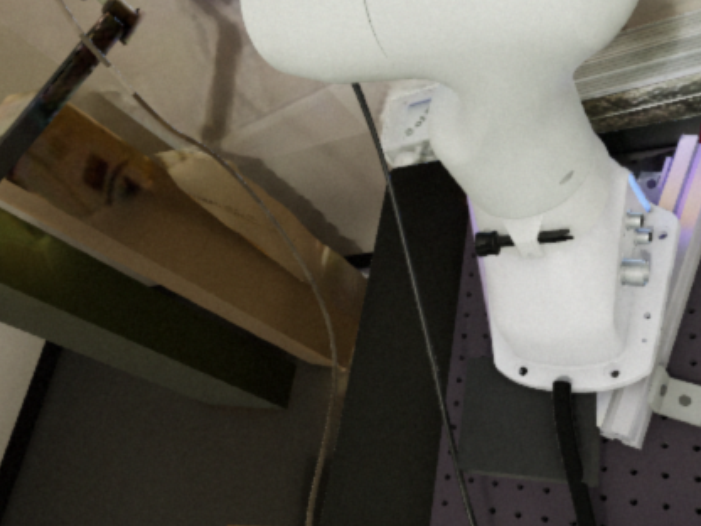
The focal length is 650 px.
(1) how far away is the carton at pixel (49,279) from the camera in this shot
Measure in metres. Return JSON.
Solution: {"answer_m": 1.24}
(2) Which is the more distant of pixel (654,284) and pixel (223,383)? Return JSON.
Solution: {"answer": "pixel (223,383)"}
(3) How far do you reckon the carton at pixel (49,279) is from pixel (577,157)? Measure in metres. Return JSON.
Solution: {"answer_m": 1.07}
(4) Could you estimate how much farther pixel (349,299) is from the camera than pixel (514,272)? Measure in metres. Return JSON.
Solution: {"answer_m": 1.03}
